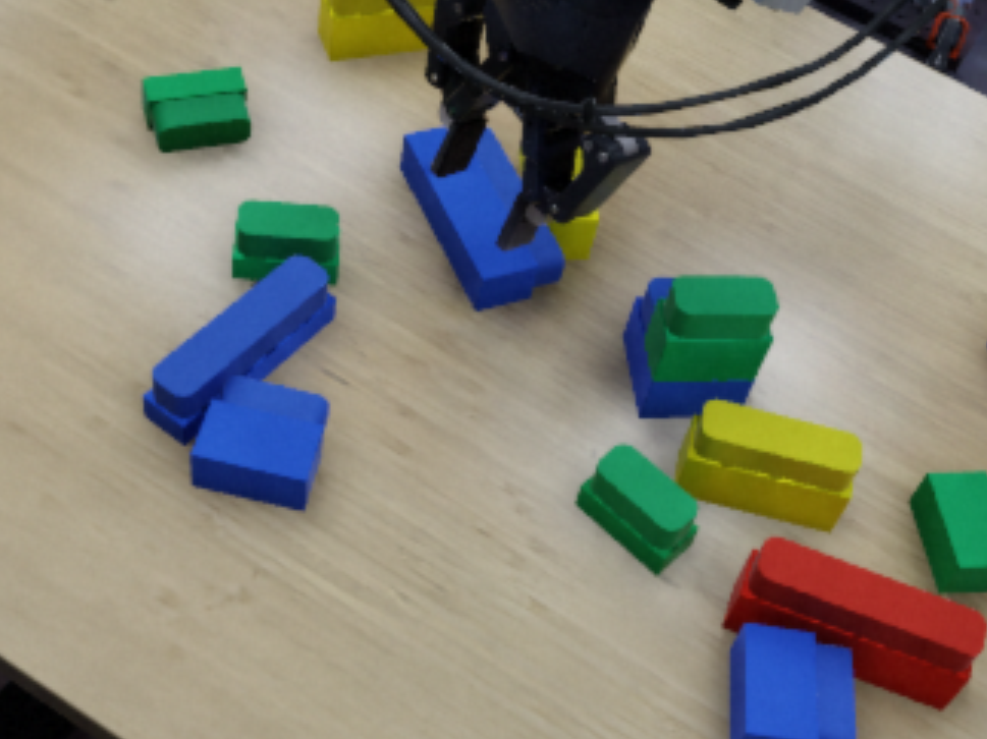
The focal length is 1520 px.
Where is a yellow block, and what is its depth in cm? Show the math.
Pixel: (814, 459)
Edge pixels: (681, 443), (852, 485)
Size in pixels = sqrt((852 - 681)**2 + (485 - 443)**2) = 176 px
Real size ~ 9.7 cm
Depth = focal length * real size / size in pixels = 1520 * 9.7 / 176 = 83.8 cm
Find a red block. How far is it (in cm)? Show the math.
Pixel: (893, 621)
Edge pixels: (736, 577), (971, 665)
Size in pixels = sqrt((971 - 736)**2 + (665 - 577)**2) = 251 px
Real size ~ 12.8 cm
Depth = focal length * real size / size in pixels = 1520 * 12.8 / 251 = 77.5 cm
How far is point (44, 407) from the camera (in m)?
0.847
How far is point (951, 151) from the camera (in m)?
1.102
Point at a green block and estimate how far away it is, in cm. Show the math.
Pixel: (692, 340)
Edge pixels: (647, 328), (769, 328)
Size in pixels = 769 - 647 = 122 px
Real size ~ 7.0 cm
Depth = focal length * real size / size in pixels = 1520 * 7.0 / 122 = 87.2 cm
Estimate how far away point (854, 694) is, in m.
0.788
